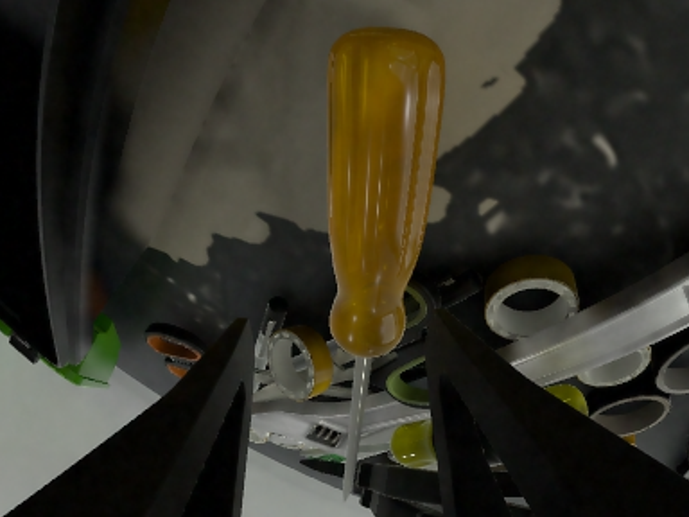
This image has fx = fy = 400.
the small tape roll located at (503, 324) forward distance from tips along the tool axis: 3.0 centimetres
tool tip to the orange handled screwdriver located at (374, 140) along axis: 1.8 centimetres
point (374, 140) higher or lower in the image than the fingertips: higher
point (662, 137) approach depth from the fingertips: 2.0 centimetres
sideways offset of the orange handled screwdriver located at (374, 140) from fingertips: right by 0.7 centimetres
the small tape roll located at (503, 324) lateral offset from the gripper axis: right by 6.3 centimetres
